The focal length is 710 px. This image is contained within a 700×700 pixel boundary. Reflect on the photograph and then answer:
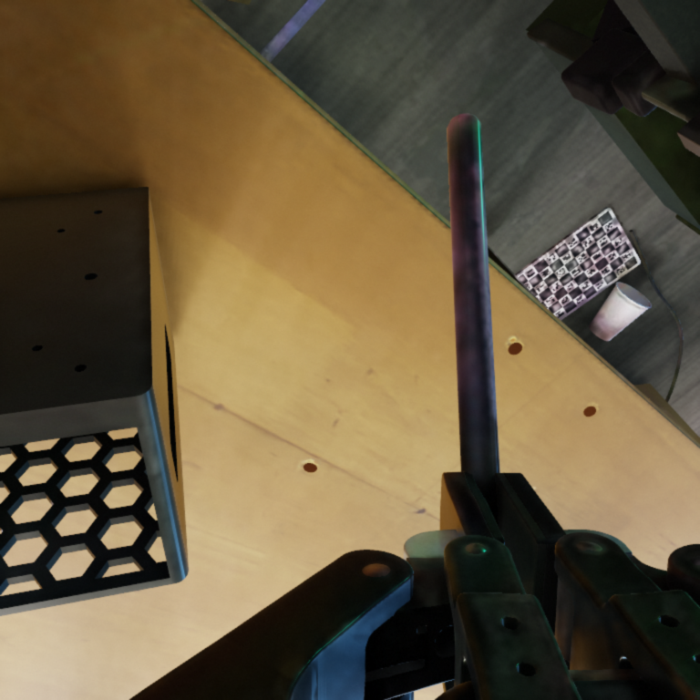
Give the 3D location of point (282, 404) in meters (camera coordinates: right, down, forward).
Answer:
(-0.035, 0.028, 0.371)

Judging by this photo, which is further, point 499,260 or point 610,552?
point 499,260

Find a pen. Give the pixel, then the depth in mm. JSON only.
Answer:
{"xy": [481, 387], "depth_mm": 172}

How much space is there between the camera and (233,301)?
328 millimetres

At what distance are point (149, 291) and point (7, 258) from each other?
0.056m

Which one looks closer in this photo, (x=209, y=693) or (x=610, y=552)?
(x=209, y=693)

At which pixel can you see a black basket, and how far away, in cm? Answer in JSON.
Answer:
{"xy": [105, 267], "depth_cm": 23.4}

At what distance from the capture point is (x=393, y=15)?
110.3cm

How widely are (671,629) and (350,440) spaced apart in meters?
0.305

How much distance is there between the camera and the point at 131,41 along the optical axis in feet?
0.840

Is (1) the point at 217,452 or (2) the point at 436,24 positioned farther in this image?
(2) the point at 436,24

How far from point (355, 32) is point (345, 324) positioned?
89.4 cm

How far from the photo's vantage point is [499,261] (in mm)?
1283

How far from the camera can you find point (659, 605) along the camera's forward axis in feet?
0.332

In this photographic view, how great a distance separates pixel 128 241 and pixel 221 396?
126 mm

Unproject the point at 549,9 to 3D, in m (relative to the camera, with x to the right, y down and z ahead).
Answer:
(0.146, -0.250, 0.520)

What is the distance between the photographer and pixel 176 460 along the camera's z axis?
0.242 meters

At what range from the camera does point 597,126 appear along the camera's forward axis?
1.297 meters

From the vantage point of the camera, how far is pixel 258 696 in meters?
0.089
